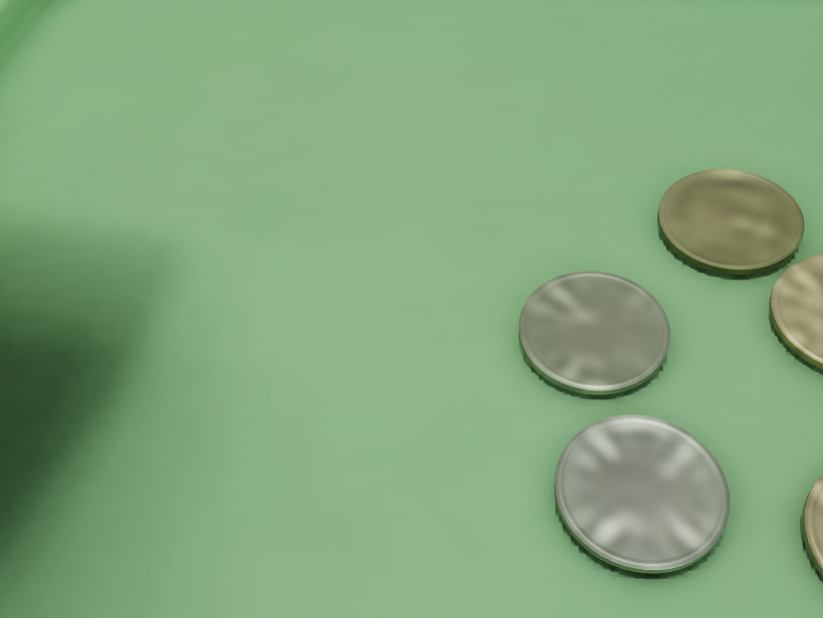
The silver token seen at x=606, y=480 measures 2.4 centimeters across.
